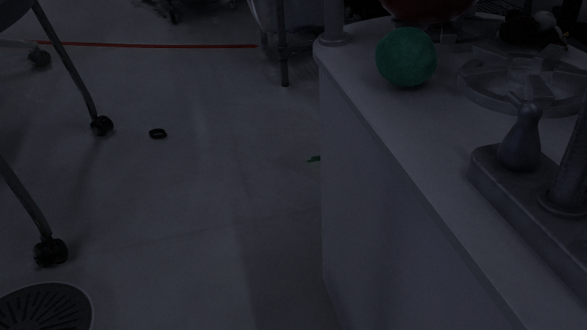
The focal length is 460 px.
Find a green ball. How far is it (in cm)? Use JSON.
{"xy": [397, 63], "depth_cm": 46.8}
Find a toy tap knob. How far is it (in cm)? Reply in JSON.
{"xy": [521, 137], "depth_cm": 32.7}
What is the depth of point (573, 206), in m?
0.296
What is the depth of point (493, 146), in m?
0.367
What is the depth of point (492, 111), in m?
0.449
